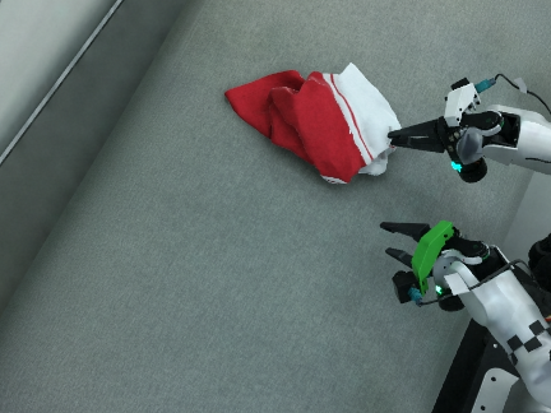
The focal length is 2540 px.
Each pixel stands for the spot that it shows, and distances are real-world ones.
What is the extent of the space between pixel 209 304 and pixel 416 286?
11.61 inches

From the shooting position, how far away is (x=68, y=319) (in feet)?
11.072

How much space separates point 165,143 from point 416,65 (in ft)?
1.401

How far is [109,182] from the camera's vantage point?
11.547 ft

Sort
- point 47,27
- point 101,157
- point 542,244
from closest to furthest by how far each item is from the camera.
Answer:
point 47,27 → point 101,157 → point 542,244

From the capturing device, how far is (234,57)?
3.662 m

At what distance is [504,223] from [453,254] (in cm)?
40.2

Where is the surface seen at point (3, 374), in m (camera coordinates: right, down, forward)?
(-0.357, 0.220, 3.334)

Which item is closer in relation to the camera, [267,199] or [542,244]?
[267,199]

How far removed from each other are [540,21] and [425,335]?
61.8 cm

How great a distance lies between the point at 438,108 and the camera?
12.222 ft

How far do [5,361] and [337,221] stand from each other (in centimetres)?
52.4

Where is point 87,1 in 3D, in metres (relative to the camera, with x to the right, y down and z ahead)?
(-0.270, -0.293, 3.644)

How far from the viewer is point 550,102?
385.8 centimetres

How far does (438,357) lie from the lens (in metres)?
3.560

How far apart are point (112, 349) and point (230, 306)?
0.591ft

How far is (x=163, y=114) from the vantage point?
3591 millimetres

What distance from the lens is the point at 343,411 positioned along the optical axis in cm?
343.1

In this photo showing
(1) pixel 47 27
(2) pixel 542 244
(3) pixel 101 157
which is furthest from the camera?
(2) pixel 542 244

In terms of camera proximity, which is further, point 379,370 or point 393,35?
point 393,35

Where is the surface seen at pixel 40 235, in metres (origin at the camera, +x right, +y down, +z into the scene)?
(-0.356, 0.043, 3.850)

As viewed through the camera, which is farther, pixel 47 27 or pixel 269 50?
pixel 269 50

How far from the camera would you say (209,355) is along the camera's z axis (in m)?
3.396
